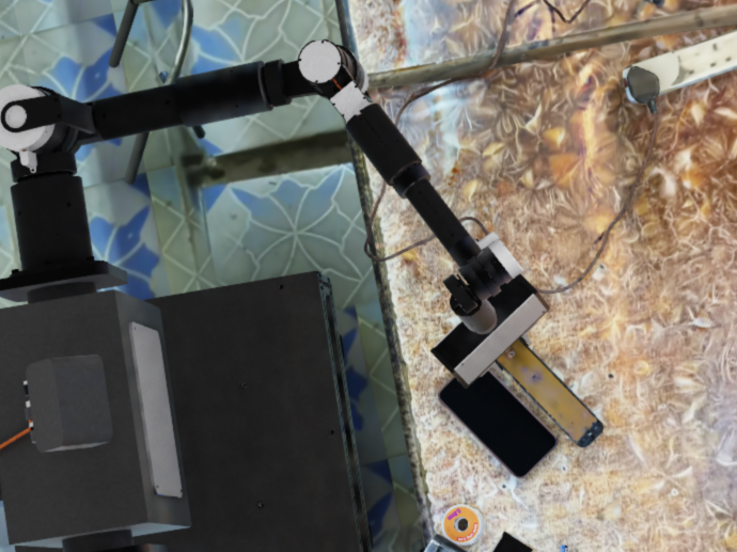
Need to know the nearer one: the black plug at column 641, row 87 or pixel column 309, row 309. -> The black plug at column 641, row 87 sits closer.
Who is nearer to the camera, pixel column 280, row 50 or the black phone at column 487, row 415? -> Going with the black phone at column 487, row 415.
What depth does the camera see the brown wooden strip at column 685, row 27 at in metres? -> Roughly 4.53 m from the viewpoint.
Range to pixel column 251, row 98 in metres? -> The camera is 4.36 m from pixel column 251, row 98.
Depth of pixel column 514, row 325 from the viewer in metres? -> Somewhere near 4.36 m.
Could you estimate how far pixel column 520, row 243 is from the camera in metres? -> 4.55 m from the camera.
